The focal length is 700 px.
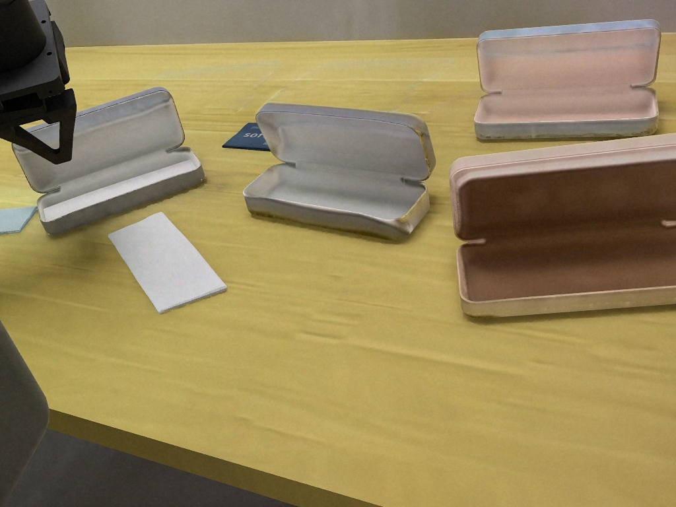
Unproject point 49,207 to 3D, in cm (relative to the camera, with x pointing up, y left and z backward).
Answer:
(4.5, 28.1, -68.4)

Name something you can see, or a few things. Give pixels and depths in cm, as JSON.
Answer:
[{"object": "beige glasses case", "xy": [549, 239], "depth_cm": 49.3}, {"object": "blue glasses case", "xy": [540, 63], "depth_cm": 67.2}, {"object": "grey glasses case", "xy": [362, 176], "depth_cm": 60.0}]

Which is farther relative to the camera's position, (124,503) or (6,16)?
(124,503)

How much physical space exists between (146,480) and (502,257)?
106.3cm

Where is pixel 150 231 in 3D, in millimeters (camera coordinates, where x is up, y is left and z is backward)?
(20, 166, -622)

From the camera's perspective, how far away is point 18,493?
4.515ft

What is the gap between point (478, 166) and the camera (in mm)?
456

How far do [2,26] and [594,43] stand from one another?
1.617ft

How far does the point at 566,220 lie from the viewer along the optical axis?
0.498 metres

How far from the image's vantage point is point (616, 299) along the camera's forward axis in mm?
438

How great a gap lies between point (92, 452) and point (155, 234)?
97.7 cm

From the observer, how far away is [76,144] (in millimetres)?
694

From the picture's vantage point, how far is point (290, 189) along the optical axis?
0.643m

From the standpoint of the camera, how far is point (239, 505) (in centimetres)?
126.4

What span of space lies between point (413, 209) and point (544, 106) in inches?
8.76

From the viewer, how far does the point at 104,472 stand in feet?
4.533

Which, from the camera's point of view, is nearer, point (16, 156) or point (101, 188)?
point (16, 156)

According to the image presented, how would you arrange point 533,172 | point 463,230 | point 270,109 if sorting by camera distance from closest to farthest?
point 533,172 → point 463,230 → point 270,109
